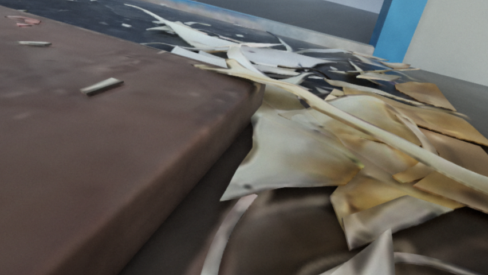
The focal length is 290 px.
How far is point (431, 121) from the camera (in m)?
0.313
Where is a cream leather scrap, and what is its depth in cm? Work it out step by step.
Position in the image: (278, 155)
Endpoints: (252, 145), (348, 182)
Size in the image = sqrt((348 - 252)^2 + (182 - 145)^2) = 103 px
True size ≈ 6.4 cm
Depth = focal length * true size / size in the image = 290 * 6.4 / 103 = 18.0 cm
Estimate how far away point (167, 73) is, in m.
0.206
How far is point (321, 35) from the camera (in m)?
0.589
